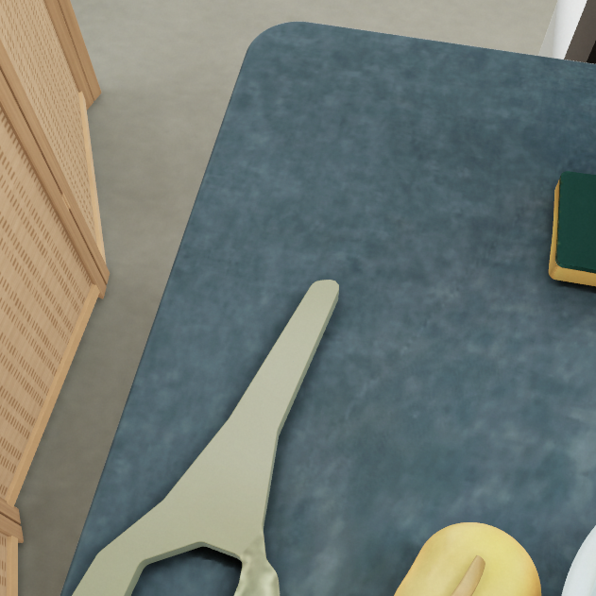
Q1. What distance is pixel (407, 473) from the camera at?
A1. ~67.4 cm

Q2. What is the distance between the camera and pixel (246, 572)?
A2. ~61.7 cm

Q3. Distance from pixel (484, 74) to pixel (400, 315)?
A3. ~32.6 cm

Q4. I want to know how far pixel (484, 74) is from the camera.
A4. ~88.3 cm

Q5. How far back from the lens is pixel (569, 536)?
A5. ~64.8 cm

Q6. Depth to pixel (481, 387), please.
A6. ~70.9 cm

